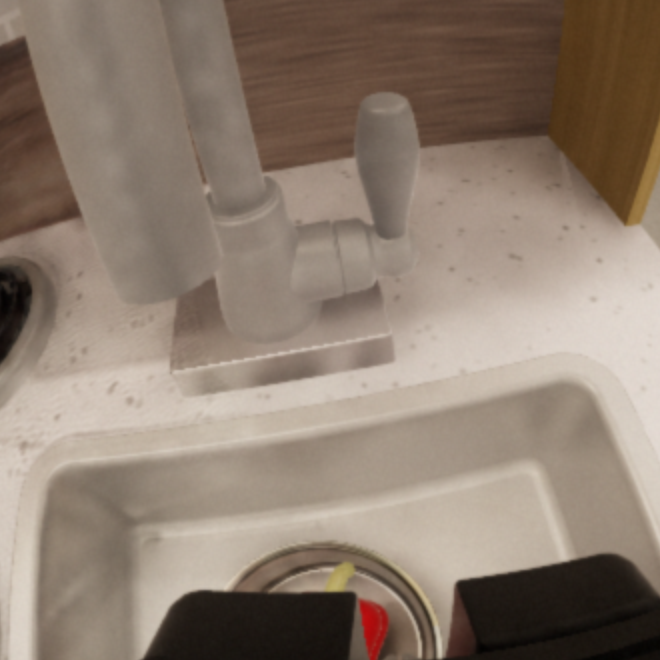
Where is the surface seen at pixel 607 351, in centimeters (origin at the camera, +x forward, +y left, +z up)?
(18.7, -12.1, -1.0)

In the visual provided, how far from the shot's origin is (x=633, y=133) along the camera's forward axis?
7.98 inches

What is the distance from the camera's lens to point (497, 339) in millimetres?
199

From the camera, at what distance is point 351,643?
3.7 cm

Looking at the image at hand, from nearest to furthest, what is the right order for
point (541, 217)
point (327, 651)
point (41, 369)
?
point (327, 651) → point (41, 369) → point (541, 217)

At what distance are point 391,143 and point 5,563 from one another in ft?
0.73

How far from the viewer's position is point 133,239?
6.0 centimetres

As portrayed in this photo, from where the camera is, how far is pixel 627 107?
201 millimetres

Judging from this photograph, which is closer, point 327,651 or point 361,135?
point 327,651

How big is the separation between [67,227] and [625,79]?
0.36 meters

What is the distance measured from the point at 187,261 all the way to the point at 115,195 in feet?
0.05

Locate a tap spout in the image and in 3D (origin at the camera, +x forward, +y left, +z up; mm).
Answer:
(117, 123), at (51, 26, 25)

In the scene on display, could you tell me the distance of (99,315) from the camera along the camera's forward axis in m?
0.24

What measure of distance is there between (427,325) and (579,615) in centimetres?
17.8

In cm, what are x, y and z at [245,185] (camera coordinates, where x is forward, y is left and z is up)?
(14.7, 2.7, 4.6)

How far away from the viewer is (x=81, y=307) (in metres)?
0.24

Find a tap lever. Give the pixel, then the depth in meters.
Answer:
(385, 123), 0.136 meters

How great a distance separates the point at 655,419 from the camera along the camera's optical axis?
6.43 inches

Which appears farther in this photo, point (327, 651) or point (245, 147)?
point (245, 147)
